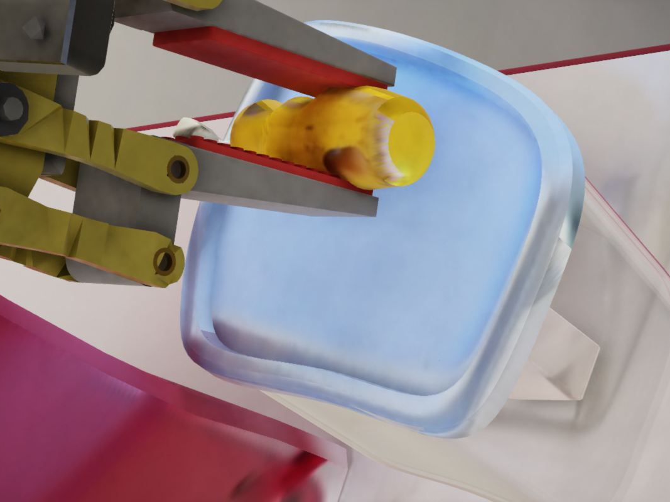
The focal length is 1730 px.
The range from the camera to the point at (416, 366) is 16.1 inches.
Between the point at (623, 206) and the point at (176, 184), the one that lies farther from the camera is the point at (623, 206).
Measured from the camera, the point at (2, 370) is 16.2 inches away.
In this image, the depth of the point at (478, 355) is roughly 15.4 inches.
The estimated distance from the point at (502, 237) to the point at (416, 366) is 1.5 inches.
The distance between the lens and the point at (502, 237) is 16.2 inches.
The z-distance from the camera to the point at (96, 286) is 25.2 inches.
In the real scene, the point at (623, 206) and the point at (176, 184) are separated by 6.8 inches, point to point.
